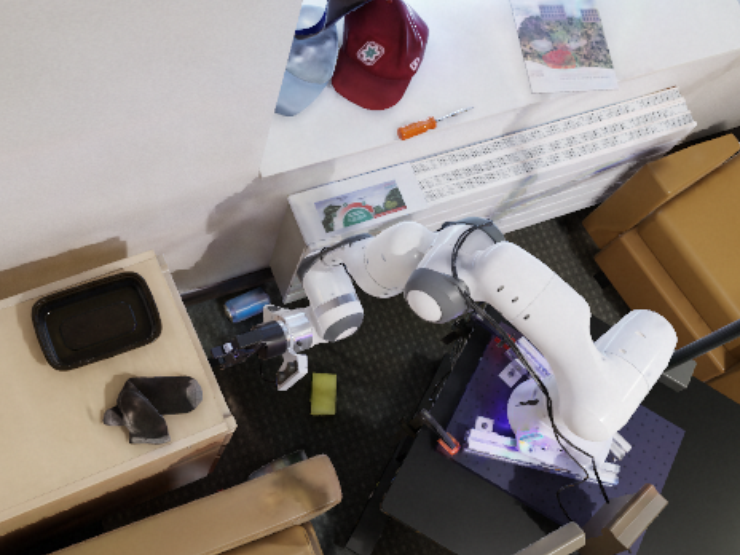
- Could you check if the brown block seen at x=629, y=520 is closer to the camera than 10 feet? Yes or no?
- yes
- Estimate depth: the surface at x=257, y=29. Tell me briefly.
- Approximately 4.9 feet.
- Looking from the camera, how much further away is the surface at x=225, y=466 than the black container seen at x=64, y=321? Tell me briefly.
- 2.3 feet.
- Could you estimate how far the yellow sponge seen at x=324, y=388 is from the camera? Tell me briefly.
- About 8.7 feet from the camera.
- If I'm looking through this camera, how far away is the dark red cap seen at x=375, y=83? Tell me briefly.
- About 6.9 feet.
- What's the distance between the brown block seen at x=629, y=520 and the dark red cap seen at x=375, y=83? Tell me briefly.
- The distance is about 3.4 feet.
- Give me the range from the camera to the printed paper seen at x=579, y=43. Tell me briefly.
- The printed paper seen at x=579, y=43 sits about 7.5 feet away.
